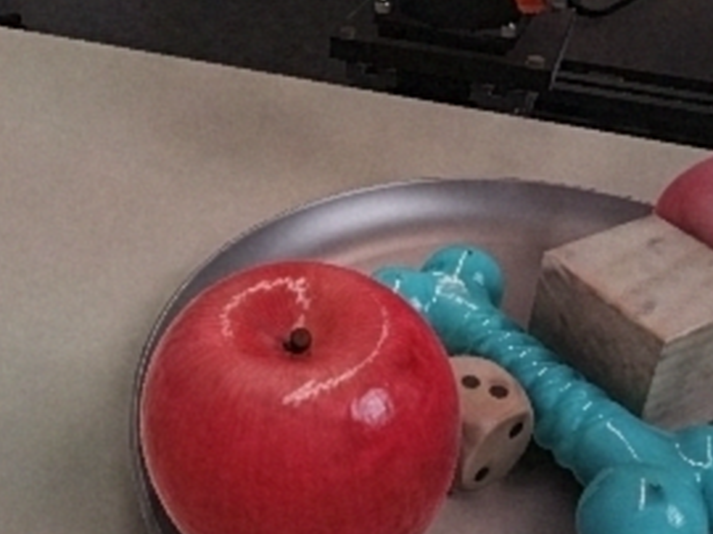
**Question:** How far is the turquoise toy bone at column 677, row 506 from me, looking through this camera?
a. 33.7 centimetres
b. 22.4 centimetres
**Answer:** b

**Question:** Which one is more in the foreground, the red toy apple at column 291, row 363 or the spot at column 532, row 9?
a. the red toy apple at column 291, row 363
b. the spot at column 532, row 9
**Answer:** a

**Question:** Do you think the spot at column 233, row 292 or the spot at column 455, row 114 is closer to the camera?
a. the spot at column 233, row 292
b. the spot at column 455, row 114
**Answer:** a

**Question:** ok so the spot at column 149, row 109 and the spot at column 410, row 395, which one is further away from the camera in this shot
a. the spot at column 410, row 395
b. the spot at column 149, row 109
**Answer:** b

